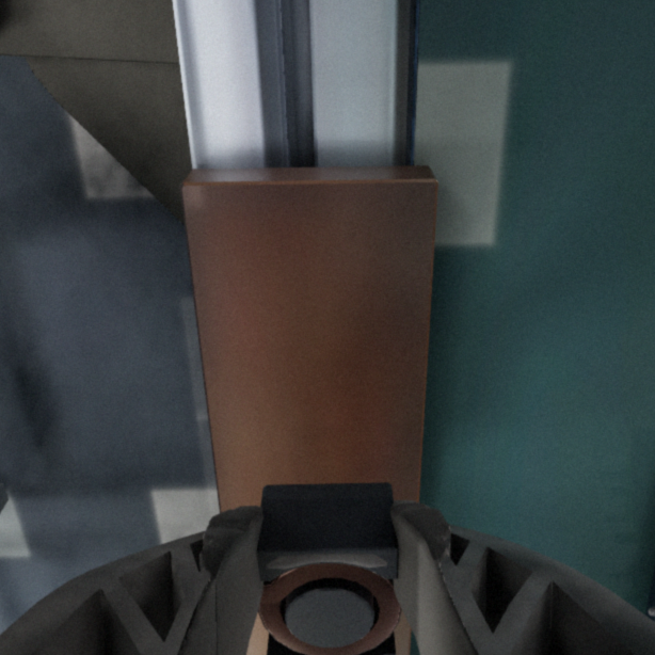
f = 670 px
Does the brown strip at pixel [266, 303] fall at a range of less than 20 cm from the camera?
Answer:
yes
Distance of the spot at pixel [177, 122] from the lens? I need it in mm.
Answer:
801
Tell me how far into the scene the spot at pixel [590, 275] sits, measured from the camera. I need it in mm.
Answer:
142
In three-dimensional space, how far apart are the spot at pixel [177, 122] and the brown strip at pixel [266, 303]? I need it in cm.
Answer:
72.9
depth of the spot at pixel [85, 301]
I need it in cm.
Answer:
97.5
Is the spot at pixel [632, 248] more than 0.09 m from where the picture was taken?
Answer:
yes
